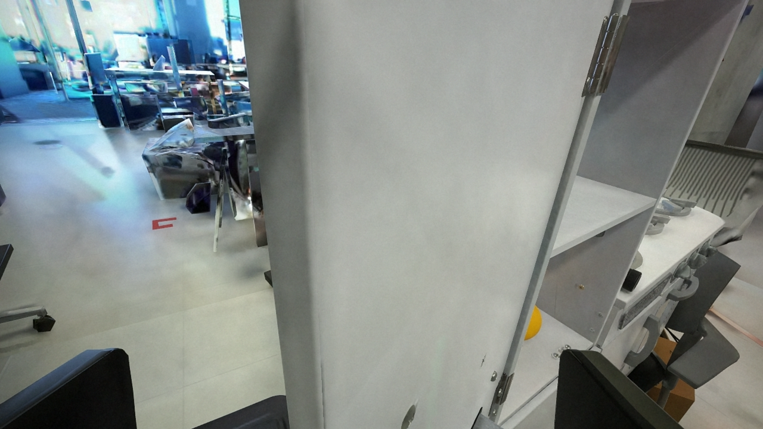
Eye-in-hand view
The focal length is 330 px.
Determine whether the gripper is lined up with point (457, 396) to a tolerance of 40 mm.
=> No.
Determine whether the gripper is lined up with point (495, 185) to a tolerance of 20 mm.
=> No.
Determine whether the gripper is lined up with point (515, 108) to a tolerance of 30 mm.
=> No.
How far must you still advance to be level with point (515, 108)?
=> Around 2.6 cm.
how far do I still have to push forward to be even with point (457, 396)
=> Around 6.9 cm.
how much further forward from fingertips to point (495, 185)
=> Around 2.8 cm.
